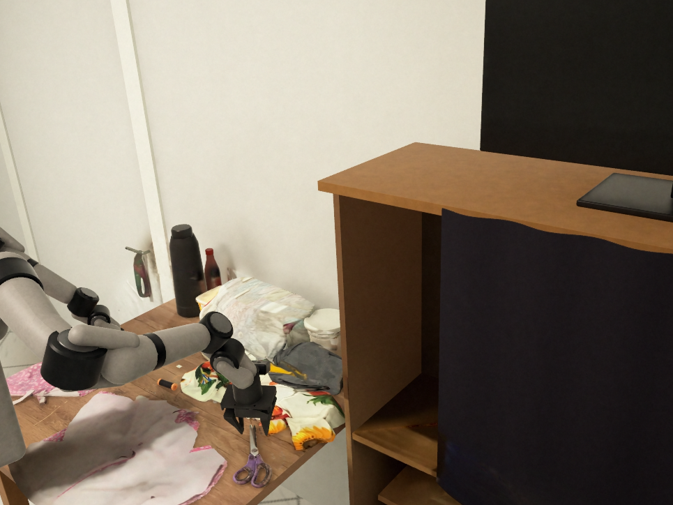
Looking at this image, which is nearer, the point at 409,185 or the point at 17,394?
the point at 409,185

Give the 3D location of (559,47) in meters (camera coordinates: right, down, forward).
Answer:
(0.362, -0.332, 1.049)

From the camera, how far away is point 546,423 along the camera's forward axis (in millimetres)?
1093

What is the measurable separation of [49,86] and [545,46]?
2142 millimetres

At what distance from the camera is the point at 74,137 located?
2.581 metres

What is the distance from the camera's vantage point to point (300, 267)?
6.524ft

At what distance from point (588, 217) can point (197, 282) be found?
137.1cm

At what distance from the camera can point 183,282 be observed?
206.2 centimetres

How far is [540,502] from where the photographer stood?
3.808ft

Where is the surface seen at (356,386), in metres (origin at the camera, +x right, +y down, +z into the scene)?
(0.046, 0.306, 1.475)

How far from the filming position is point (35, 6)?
2.437 metres

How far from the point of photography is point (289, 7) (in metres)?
1.674

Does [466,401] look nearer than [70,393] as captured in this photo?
Yes

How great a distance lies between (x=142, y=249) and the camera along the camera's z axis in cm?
254.2

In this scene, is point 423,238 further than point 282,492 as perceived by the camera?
No

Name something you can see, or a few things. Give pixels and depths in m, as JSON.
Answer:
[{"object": "tall black flask", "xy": [186, 254], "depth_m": 2.031}, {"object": "purple handled scissors", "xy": [254, 465], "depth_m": 1.442}]

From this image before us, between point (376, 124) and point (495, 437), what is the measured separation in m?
0.817

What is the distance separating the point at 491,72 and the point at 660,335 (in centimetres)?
52.0
